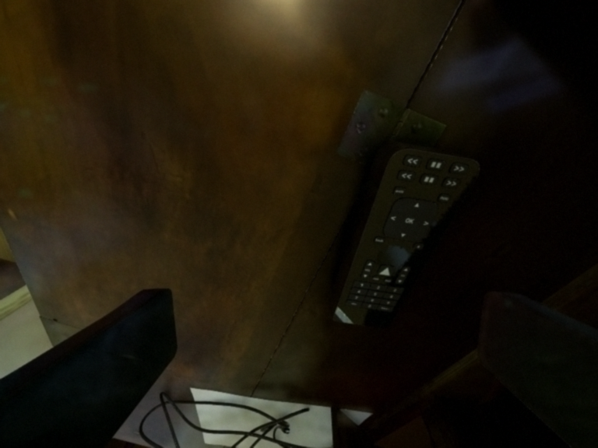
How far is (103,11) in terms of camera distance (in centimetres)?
12.4

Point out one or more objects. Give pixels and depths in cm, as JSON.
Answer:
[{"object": "black remote control", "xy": [437, 179], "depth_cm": 12.5}, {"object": "black cable", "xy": [286, 425], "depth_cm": 32.8}]

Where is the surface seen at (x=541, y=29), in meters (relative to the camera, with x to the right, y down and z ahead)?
(0.131, -0.106, 0.111)

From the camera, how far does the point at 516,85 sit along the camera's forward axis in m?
0.123

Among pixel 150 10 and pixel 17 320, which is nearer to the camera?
pixel 150 10

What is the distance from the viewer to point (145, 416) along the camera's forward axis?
0.352 m

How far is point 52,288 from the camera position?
26.0 centimetres

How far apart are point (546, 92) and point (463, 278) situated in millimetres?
151

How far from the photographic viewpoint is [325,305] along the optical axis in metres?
0.226

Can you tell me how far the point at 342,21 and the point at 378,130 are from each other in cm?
6.4

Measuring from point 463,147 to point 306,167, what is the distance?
0.359 ft

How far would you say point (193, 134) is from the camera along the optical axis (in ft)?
0.502

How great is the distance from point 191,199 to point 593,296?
379 mm

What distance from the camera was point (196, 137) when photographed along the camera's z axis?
15.4cm

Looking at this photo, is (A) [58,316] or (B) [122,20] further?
(A) [58,316]

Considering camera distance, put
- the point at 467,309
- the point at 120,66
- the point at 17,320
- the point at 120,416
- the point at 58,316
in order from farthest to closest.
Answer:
the point at 17,320, the point at 58,316, the point at 467,309, the point at 120,66, the point at 120,416

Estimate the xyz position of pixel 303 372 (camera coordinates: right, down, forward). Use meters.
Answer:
(0.006, 0.216, 0.297)

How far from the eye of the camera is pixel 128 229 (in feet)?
0.664
